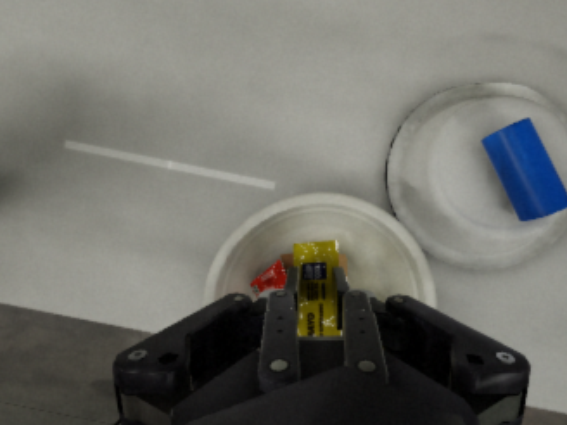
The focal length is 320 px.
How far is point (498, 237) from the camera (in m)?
0.227
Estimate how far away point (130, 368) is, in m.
0.098
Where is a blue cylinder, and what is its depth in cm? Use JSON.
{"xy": [533, 185], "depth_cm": 19.7}
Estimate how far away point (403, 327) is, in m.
0.141
